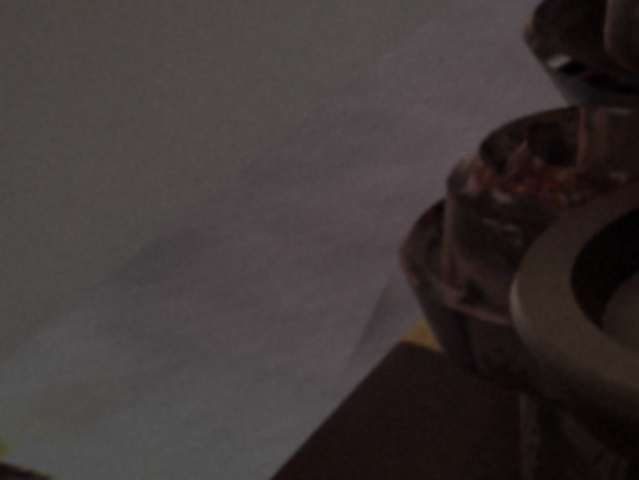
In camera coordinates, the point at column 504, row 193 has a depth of 72.2 centimetres.
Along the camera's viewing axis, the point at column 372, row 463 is 80.5 centimetres out.
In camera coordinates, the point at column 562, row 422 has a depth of 75.0 centimetres.
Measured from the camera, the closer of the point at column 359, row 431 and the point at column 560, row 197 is the point at column 560, row 197.
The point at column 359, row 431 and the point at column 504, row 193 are 13.8 centimetres apart.
